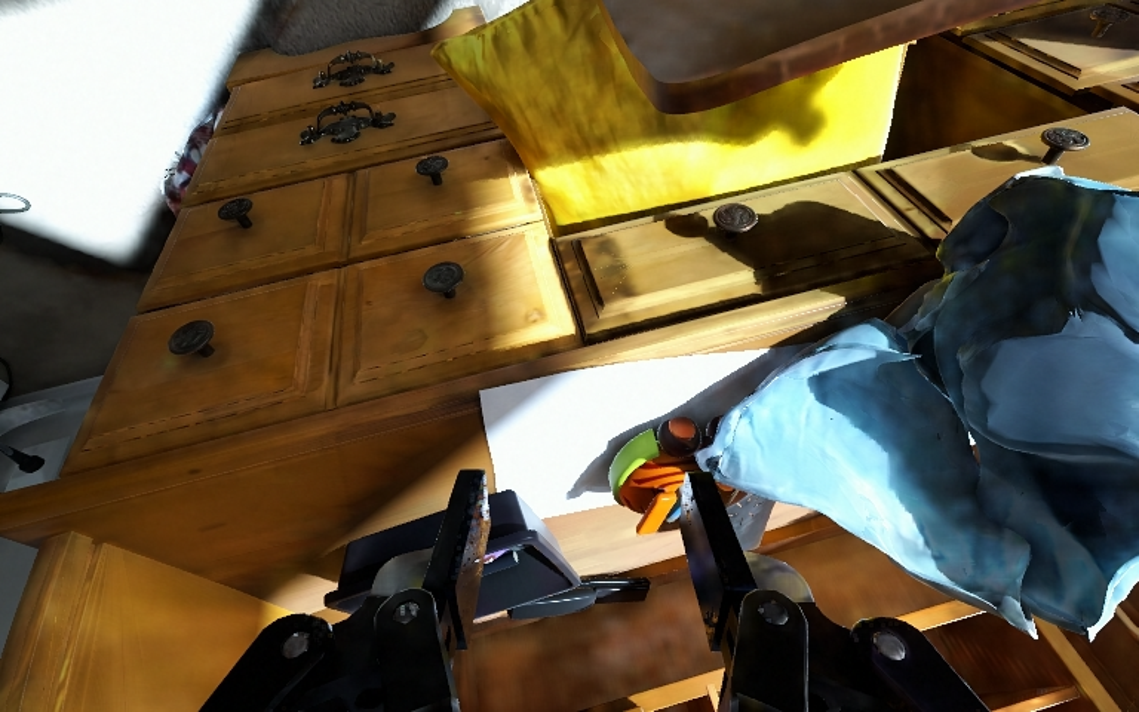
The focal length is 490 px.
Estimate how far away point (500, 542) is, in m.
0.363
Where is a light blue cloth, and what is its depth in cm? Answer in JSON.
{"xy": [892, 466], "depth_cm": 31.3}
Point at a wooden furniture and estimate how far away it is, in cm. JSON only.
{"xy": [279, 159], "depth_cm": 54.5}
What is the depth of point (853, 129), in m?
0.491
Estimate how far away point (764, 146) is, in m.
0.474
